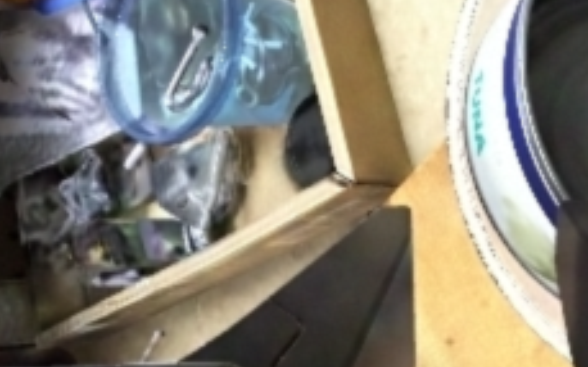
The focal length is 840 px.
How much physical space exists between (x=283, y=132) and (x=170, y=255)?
77 millimetres

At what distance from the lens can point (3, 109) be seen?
1.535ft

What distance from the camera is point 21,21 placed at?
475mm

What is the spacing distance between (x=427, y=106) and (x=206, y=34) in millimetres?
103

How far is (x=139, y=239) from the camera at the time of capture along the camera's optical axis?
401 millimetres

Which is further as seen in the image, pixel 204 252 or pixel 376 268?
pixel 204 252

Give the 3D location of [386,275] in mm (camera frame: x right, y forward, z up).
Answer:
(9, 80, -9)

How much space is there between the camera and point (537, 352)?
0.784 feet

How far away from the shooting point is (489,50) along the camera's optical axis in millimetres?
161

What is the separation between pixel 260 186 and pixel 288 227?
0.174ft

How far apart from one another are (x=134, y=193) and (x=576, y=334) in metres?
0.346

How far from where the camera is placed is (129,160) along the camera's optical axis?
423 mm

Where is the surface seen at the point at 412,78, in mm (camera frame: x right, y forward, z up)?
(44, 308, 39)

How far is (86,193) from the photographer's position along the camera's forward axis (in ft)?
1.377

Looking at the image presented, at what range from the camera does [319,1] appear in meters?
0.303
